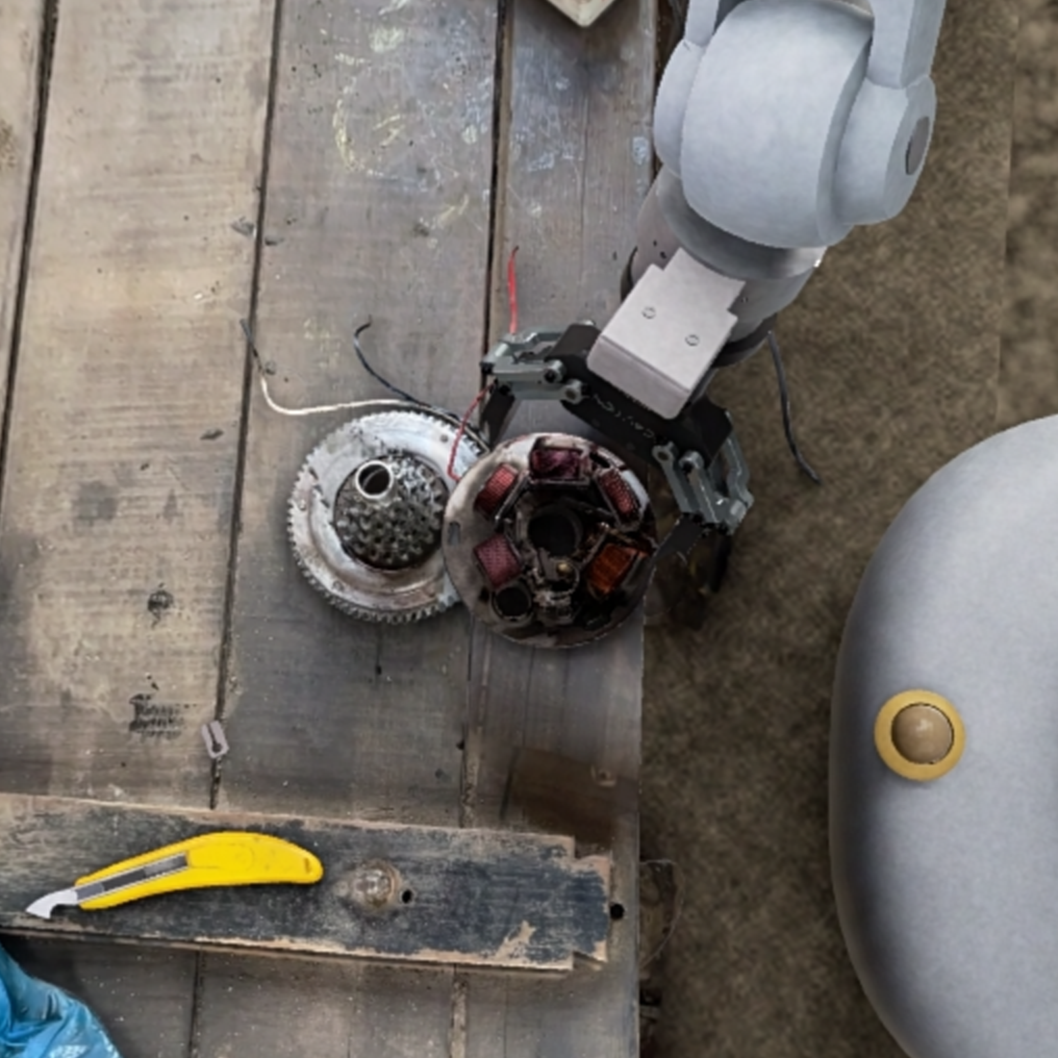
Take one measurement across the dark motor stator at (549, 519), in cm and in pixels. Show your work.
True size ≈ 12.0 cm
Endpoints: (549, 433), (549, 647)
Size in the image = 647 - 433 = 214 px
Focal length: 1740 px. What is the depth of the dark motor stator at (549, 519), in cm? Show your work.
Depth = focal length · true size / size in the image = 1740 · 12.0 / 214 = 97.6 cm
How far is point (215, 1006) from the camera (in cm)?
92.3
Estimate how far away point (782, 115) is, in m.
0.621
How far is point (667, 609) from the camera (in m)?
1.514
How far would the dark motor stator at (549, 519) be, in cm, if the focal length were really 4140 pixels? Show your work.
Depth = focal length · true size / size in the image = 4140 · 12.0 / 214 = 232.1 cm
